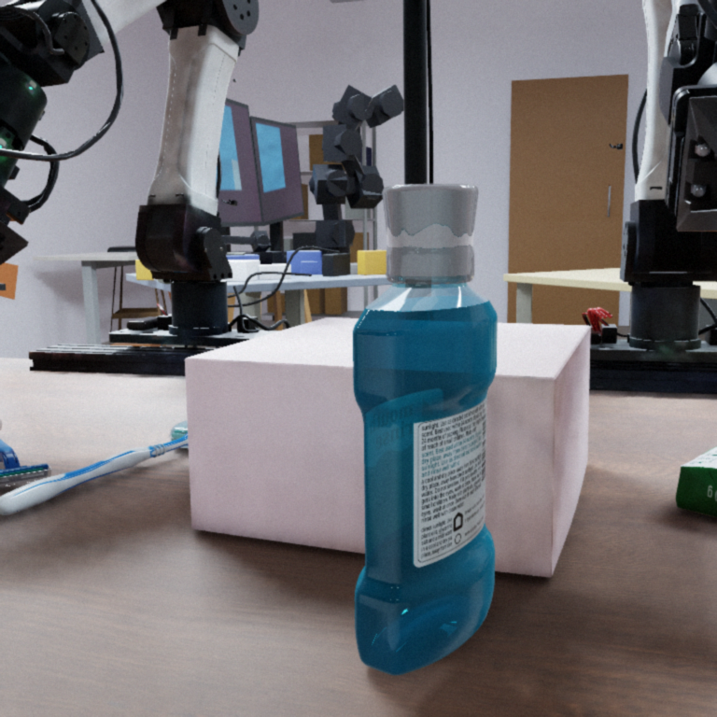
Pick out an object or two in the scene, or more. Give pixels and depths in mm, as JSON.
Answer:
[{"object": "black cable", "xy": [428, 4], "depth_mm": 792}, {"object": "teal mouthwash bottle", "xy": [426, 595], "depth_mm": 279}, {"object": "blue razor", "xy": [13, 469], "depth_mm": 497}]

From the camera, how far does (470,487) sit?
0.298 metres

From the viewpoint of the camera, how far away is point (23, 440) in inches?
24.08

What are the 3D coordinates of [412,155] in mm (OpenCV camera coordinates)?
(54, -205, 800)

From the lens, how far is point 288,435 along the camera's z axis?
0.393 metres

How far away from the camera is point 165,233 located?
2.724ft

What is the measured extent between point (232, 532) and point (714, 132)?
0.304m

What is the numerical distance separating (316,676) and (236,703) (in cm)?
3.1

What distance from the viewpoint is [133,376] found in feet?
2.846

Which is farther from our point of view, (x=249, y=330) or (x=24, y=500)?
(x=249, y=330)

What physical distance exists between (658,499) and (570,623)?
17.0 centimetres

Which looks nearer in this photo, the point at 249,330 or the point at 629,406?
the point at 629,406

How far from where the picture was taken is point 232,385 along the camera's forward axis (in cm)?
40.1

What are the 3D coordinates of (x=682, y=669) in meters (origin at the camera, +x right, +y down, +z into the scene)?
(0.117, 0.113, 0.287)

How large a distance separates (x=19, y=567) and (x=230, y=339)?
48.8 centimetres

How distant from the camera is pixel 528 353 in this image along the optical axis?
1.343ft

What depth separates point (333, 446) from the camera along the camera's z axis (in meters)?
0.385

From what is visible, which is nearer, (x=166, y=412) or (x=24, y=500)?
(x=24, y=500)
